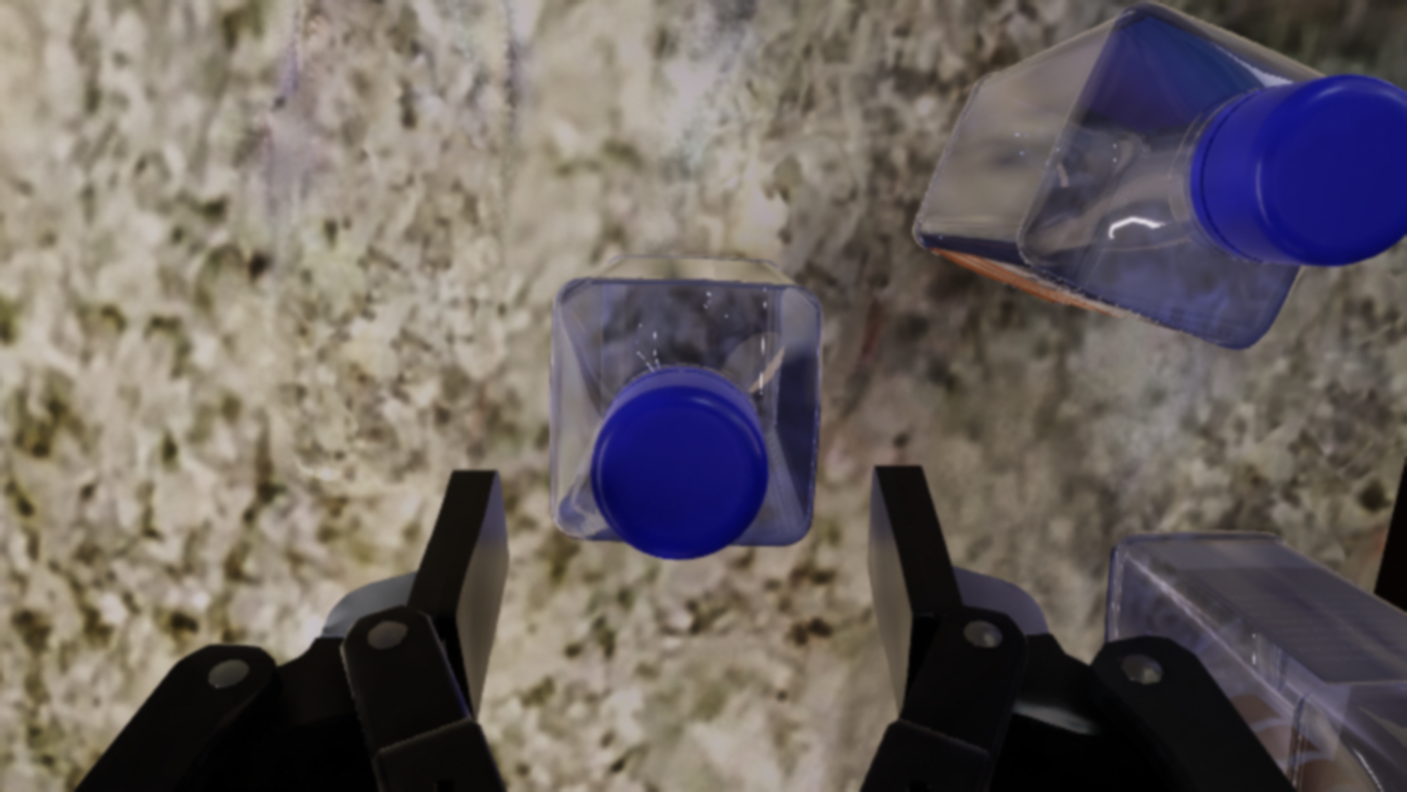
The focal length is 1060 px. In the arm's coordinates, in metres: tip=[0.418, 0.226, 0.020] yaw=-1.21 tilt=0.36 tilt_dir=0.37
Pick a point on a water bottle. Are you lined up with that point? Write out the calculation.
Water bottle: at (1078, 215)
Where the gripper would land: (691, 453)
Gap right in the picture ≈ 0.078 m
Gap up in the picture ≈ 0.048 m
Picture right, in the arm's axes = (cos(yaw), sin(yaw)) = (cos(-1.21), sin(-1.21)) = (0.353, -0.936)
Picture up, in the arm's axes = (-sin(yaw), cos(yaw)) = (0.936, 0.353)
Move = gap right × picture right + gap up × picture up = 0.078 × (0.353, -0.936) + 0.048 × (0.936, 0.353) = (0.072, -0.056) m
New position = tip + move = (0.418, 0.226) + (0.072, -0.056) = (0.490, 0.170) m
Length of the move = √(0.072² + (-0.056)²) = 0.091 m
Lined up (within 0.02 m)? 0.091 ≥ 0.02, so no
